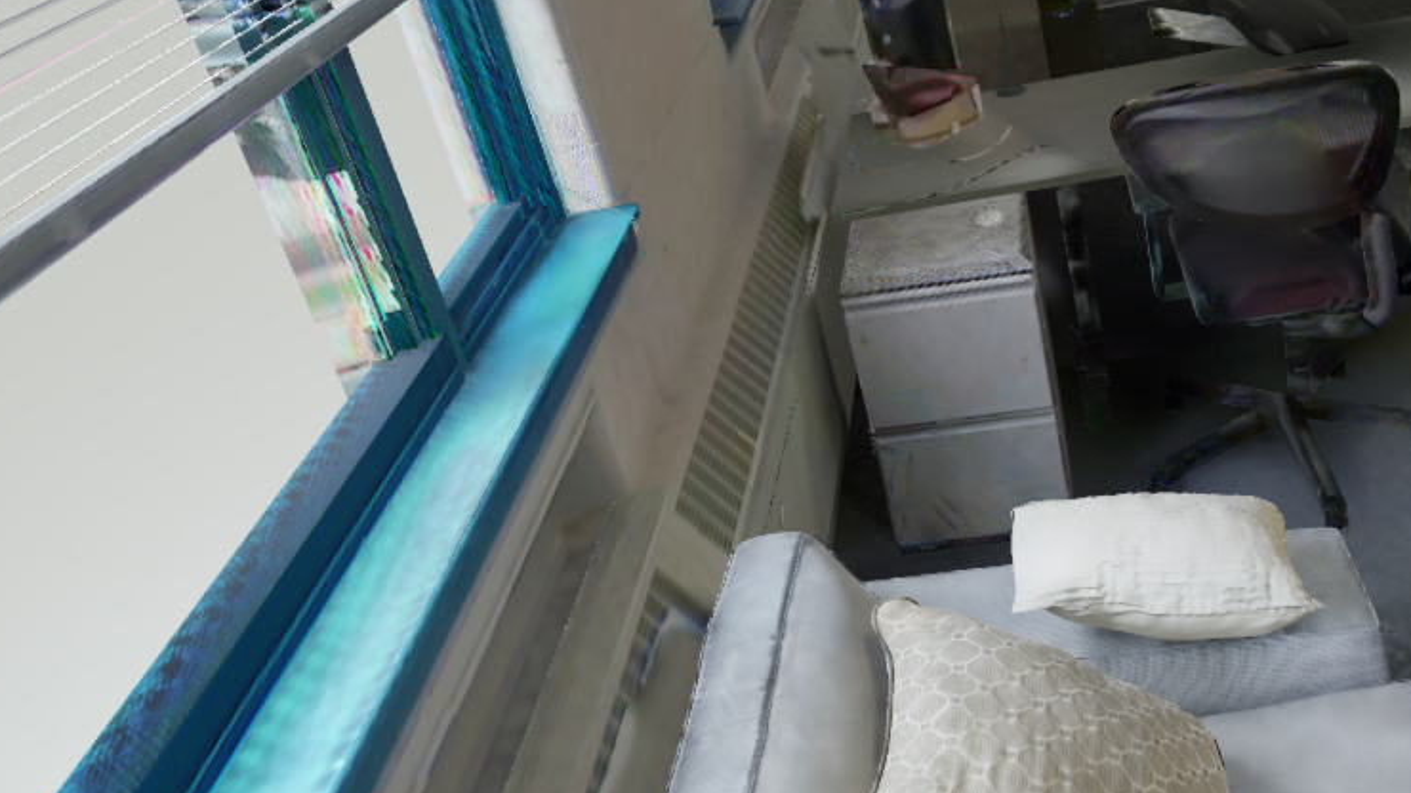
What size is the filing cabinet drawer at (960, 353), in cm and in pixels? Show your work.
Real size ≈ 37.8 cm
Endpoints: (860, 371), (1046, 338)
Apparent size = √((1046 - 860)² + (371 - 338)²) = 189 px
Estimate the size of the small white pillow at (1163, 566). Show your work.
Real size ≈ 37.9 cm
Endpoints: (1014, 566), (1290, 566)
Apparent size = 1290 - 1014 = 276 px
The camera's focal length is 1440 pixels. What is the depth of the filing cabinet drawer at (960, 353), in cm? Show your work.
Depth = focal length × real size / apparent size = 1440 × 37.8 / 189 = 288.0 cm
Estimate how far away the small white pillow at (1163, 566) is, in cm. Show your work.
Depth = focal length × real size / apparent size = 1440 × 37.9 / 276 = 197.7 cm
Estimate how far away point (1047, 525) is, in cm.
207.7
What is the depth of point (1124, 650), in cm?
202.8
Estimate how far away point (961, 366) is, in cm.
287.9
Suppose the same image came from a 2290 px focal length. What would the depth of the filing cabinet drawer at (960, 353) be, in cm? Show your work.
Depth = focal length × real size / apparent size = 2290 × 37.8 / 189 = 458.0 cm
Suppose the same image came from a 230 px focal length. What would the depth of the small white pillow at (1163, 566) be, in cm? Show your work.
Depth = focal length × real size / apparent size = 230 × 37.9 / 276 = 31.6 cm
